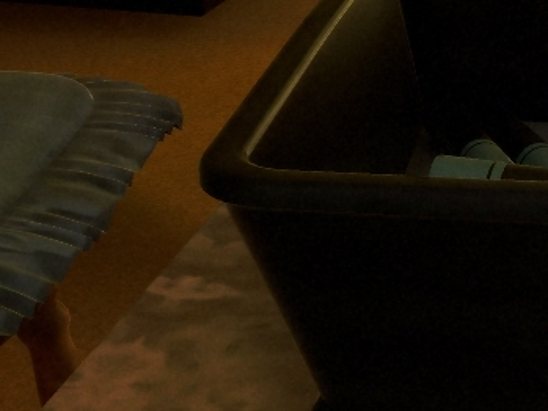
Question: Is the surface at x=38, y=116 or the surface at x=47, y=338 the nearer one?
Answer: It looks like the surface at x=38, y=116 is nearer.

Question: dist the surface at x=410, y=394 to the surface at x=231, y=210?
Answer: Approximately 44 mm.

Question: What is the depth value of the surface at x=192, y=325?
Answer: Looks like 256 mm.

Question: Which sits further from the lens, the surface at x=468, y=218 or the surface at x=410, y=394?
Answer: I'd go with the surface at x=410, y=394.

Question: Tell me which of the surface at x=231, y=210 and the surface at x=186, y=385 is more distant from the lens.
Answer: The surface at x=186, y=385 is the more distant one.

Question: Tell me how far it is between the surface at x=468, y=218 and the surface at x=38, y=116.
Answer: I get 546 mm.

Question: Give an estimate of the distance between the surface at x=192, y=325 and the surface at x=186, y=385.
Answer: Straight line: 22 mm.

